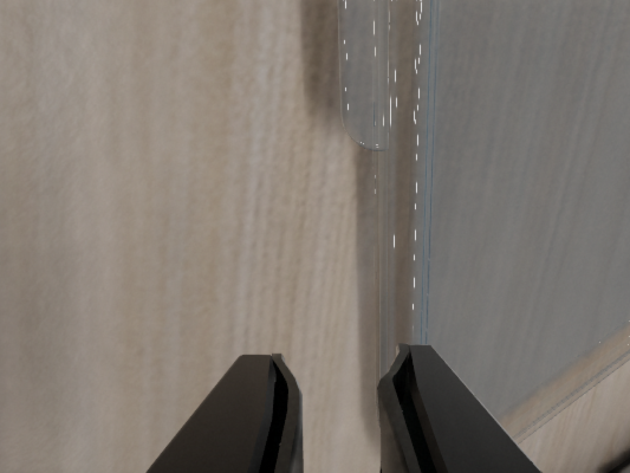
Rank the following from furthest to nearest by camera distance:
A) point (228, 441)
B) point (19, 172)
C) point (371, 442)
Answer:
point (371, 442)
point (19, 172)
point (228, 441)

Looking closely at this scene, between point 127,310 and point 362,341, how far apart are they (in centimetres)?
5.4

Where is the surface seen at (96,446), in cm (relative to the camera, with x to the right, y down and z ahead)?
(-3.2, 3.1, 13.2)

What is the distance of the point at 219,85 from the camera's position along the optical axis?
4.66 inches

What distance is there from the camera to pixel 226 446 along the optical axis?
0.213ft

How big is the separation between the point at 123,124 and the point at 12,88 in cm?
1.5

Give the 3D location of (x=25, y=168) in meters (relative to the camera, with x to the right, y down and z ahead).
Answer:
(-0.034, -0.008, 0.105)

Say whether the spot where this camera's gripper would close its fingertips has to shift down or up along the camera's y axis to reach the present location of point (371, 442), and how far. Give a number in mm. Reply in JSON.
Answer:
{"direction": "down", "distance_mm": 24}

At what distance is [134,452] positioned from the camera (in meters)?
0.138

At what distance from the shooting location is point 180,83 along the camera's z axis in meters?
0.114

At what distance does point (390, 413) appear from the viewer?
6.9 cm

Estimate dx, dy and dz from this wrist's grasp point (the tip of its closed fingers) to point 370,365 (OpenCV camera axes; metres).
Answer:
(0.007, 0.006, 0.079)

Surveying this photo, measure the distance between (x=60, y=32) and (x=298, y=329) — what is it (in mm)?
68

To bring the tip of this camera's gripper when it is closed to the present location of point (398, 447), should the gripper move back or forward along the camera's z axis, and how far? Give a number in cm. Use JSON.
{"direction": "back", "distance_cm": 2.7}

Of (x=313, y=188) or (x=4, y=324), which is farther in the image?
(x=313, y=188)

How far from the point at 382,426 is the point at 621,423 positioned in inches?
8.76

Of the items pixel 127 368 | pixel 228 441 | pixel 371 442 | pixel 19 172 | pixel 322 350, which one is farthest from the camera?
pixel 371 442

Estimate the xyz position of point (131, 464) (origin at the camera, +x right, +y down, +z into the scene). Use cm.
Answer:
(-2.8, 3.5, 13.9)

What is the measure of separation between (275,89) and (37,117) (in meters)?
0.035

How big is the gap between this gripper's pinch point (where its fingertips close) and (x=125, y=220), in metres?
0.044

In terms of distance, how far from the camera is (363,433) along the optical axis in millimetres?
178

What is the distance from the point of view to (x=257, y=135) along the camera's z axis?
126 millimetres

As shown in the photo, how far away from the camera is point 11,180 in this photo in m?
0.105

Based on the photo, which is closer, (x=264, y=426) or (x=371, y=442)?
(x=264, y=426)

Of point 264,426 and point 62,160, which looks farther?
point 62,160

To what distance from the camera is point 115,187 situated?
0.115 metres
